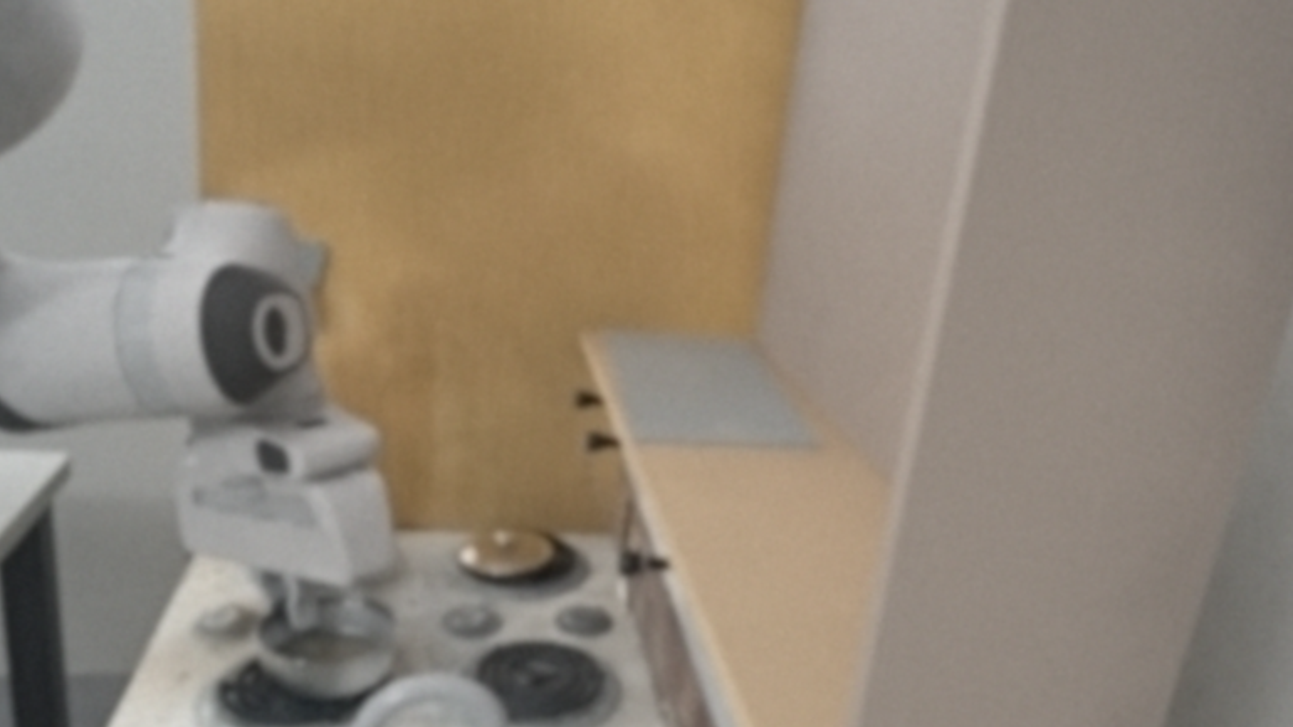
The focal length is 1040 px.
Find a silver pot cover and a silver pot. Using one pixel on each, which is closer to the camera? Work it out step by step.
Silver pot cover: at (511, 559), depth ≈ 93.0 cm
Silver pot: at (355, 622), depth ≈ 77.7 cm
Comparison: 77.7 < 93.0
Closer: silver pot
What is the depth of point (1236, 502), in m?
1.17
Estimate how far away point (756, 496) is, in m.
0.65
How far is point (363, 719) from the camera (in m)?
0.54
